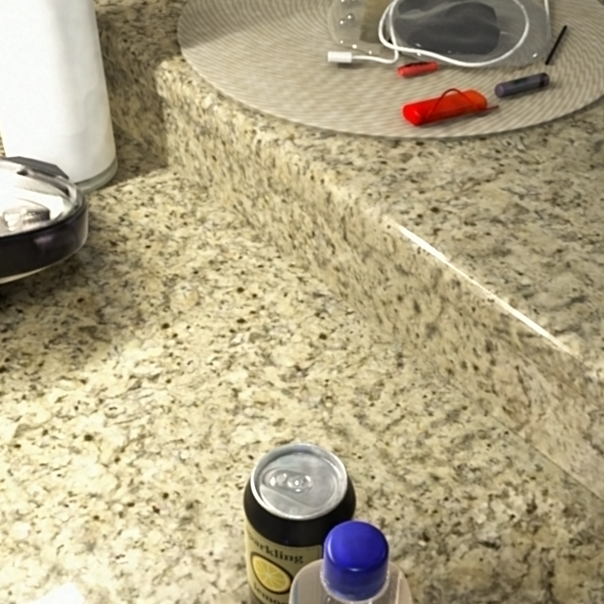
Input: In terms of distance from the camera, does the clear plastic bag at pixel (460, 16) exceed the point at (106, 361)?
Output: yes
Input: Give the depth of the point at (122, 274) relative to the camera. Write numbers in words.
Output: eight hundred eighty-six millimetres
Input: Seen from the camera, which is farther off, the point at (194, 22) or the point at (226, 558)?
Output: the point at (194, 22)
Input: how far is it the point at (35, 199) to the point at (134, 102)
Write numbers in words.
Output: one hundred ninety-eight millimetres
